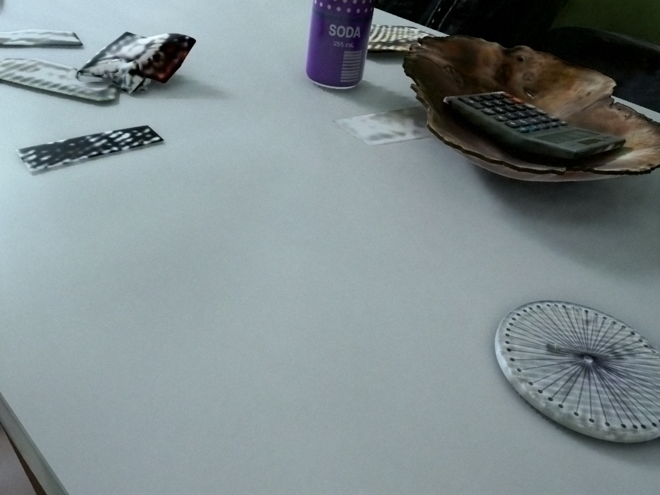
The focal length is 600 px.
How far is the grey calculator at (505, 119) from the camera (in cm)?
54.3
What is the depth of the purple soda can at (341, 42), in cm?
65.1
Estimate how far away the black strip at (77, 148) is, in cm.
48.1
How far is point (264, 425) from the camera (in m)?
0.287
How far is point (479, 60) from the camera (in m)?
0.664
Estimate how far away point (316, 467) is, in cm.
27.1
